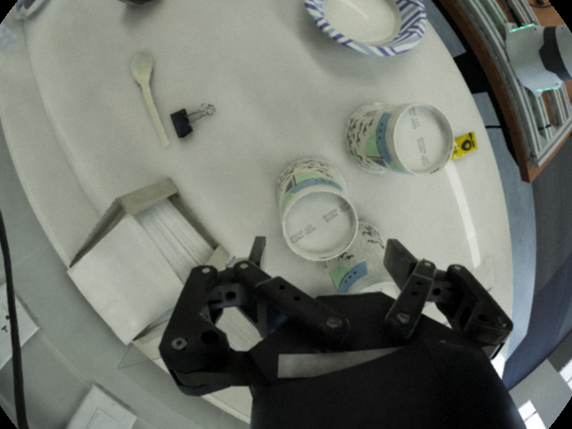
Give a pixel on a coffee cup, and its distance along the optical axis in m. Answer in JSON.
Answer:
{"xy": [400, 130], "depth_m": 0.163}

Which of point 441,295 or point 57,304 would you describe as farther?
point 57,304

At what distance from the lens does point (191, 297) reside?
0.283ft

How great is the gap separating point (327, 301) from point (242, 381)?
0.047 metres

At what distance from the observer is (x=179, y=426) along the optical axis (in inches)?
8.75

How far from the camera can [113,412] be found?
15.7cm

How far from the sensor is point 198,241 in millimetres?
292

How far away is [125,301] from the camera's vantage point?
0.242 metres

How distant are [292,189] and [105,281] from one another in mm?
262

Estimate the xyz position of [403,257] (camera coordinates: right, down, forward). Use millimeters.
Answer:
(72, 26, 130)

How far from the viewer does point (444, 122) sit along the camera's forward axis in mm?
155

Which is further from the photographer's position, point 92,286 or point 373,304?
point 92,286

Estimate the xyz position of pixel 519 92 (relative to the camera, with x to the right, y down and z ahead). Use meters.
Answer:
(0.524, -0.271, 0.285)

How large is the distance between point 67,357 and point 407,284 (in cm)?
35.6

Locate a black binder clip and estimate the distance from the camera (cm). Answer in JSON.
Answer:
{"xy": [181, 131], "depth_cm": 25.7}

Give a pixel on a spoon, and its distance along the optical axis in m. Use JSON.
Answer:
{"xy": [140, 66], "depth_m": 0.236}

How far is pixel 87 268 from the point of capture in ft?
0.719

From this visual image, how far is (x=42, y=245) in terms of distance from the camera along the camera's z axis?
199 millimetres

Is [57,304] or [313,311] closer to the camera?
[313,311]

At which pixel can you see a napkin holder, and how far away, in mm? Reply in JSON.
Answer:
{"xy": [150, 197], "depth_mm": 230}

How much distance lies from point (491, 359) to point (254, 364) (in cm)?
10.4
